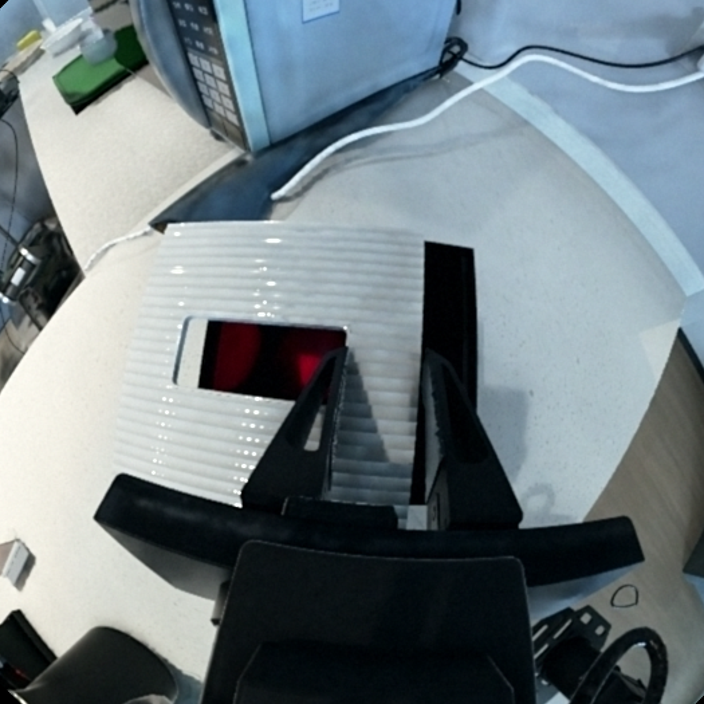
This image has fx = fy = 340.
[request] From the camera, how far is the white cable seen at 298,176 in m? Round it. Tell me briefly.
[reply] Close to 0.32 m.
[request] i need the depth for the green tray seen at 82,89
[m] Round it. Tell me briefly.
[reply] Roughly 0.35 m from the viewpoint.
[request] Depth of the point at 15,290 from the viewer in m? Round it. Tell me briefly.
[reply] 0.67 m or so.
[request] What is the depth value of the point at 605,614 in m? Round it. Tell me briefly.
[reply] That's 0.95 m.
